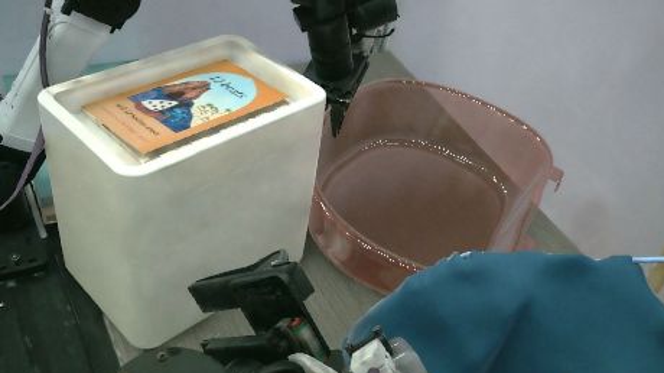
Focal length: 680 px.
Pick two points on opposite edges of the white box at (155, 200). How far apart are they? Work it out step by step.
Real span ≈ 32.6 cm
Edge pixels: (59, 229), (318, 152)
Apparent span = √((318 − 59)² + (229 − 152)²) = 270 px
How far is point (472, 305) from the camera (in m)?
0.486
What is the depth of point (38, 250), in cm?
87.6
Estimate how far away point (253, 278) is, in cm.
39.8
